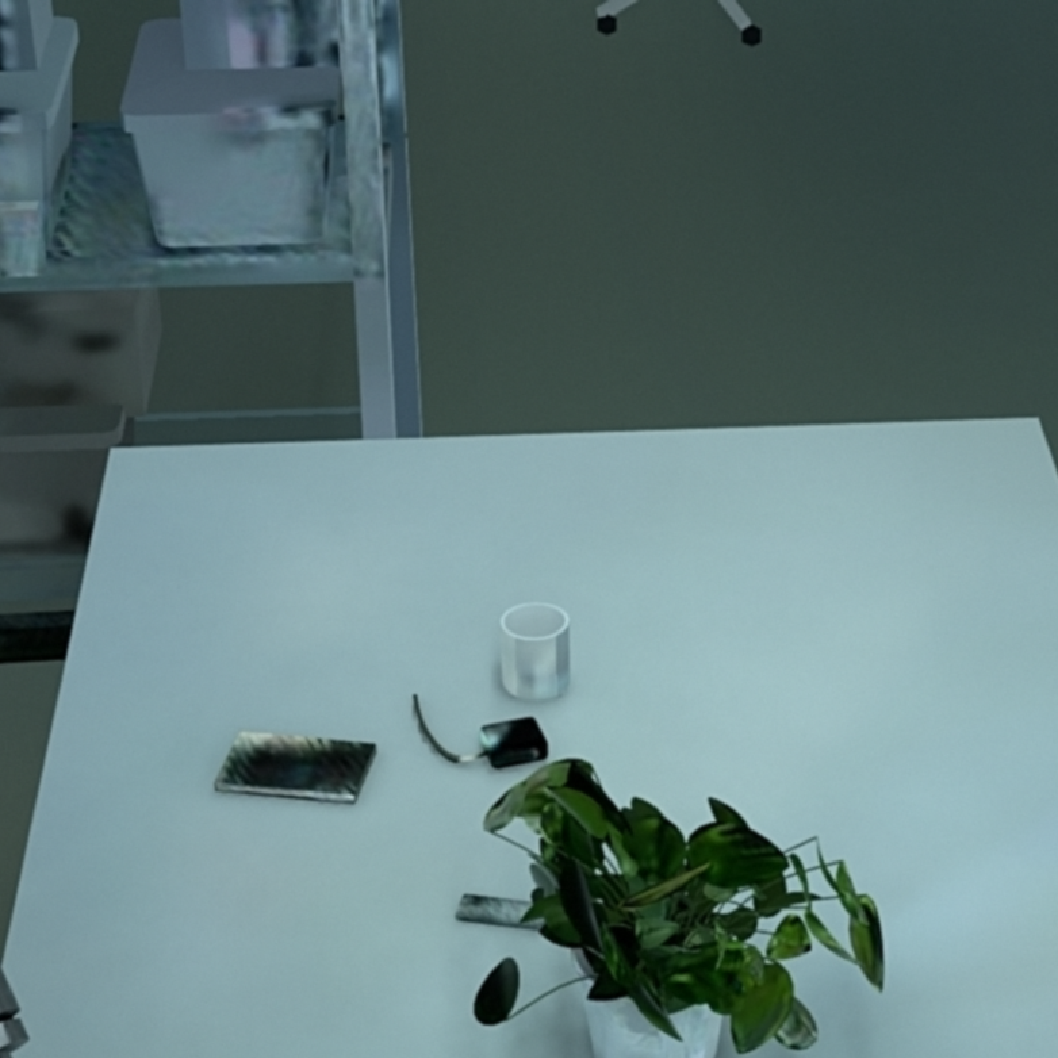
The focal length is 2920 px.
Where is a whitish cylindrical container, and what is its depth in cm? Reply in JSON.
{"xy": [545, 666], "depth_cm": 330.5}
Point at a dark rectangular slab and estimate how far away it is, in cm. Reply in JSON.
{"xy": [272, 773], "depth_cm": 319.3}
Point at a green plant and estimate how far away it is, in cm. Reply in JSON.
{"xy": [656, 968], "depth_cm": 266.4}
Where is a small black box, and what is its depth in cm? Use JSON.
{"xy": [501, 750], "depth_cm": 320.3}
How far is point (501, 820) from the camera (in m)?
2.737
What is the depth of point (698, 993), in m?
2.654
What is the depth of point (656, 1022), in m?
2.674
